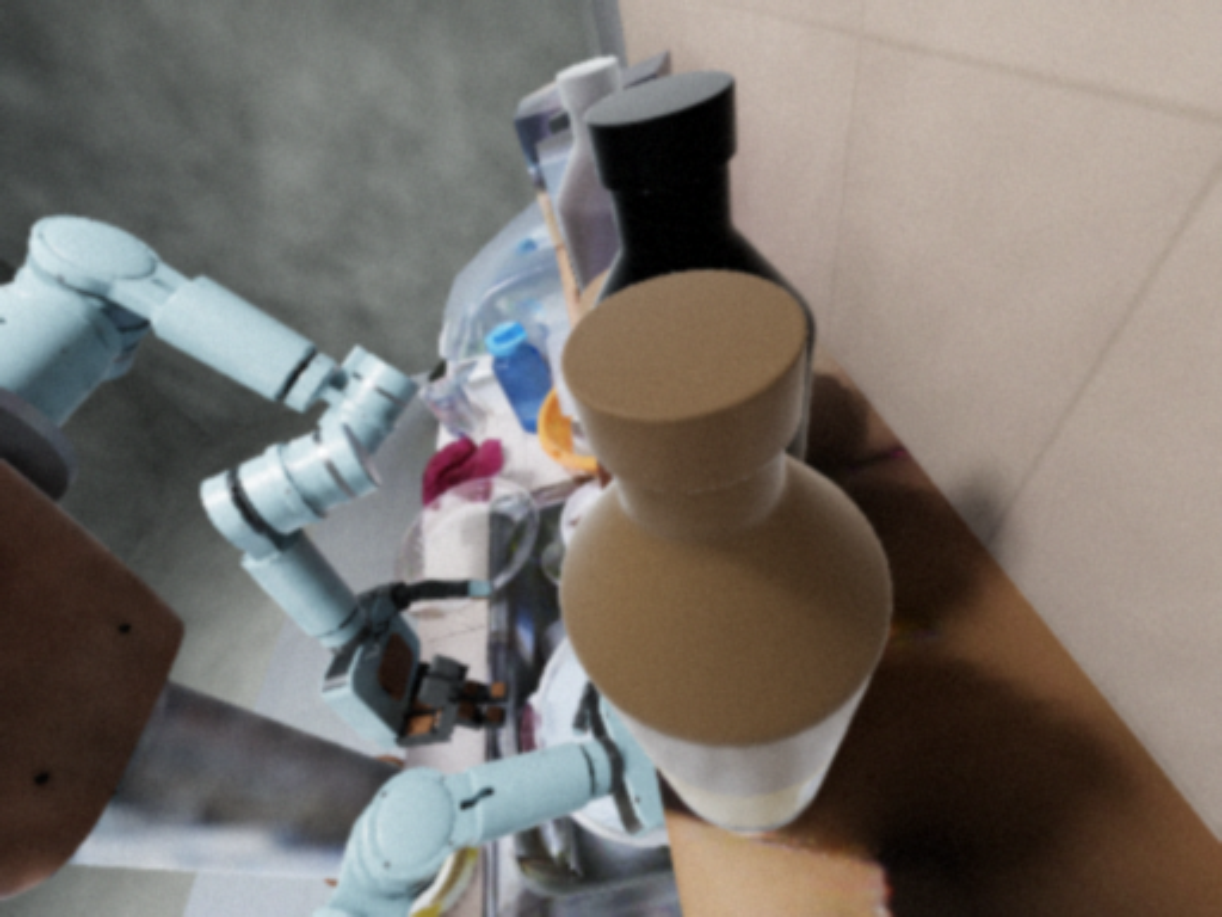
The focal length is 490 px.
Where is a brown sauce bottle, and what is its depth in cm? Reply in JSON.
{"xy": [721, 688], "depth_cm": 9.1}
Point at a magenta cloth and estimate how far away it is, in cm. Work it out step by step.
Location: (447, 462)
Opposite edges: (422, 481), (500, 447)
Size in the image = √((500 - 422)² + (481 - 447)²) = 85 px
Actual size ≈ 17.1 cm
Depth = focal length × actual size / size in the image = 490 × 17.1 / 85 = 98.6 cm
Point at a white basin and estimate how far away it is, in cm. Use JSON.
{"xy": [531, 739], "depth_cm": 61.6}
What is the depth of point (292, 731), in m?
0.562
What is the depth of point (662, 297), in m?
0.078
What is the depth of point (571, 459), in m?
0.820
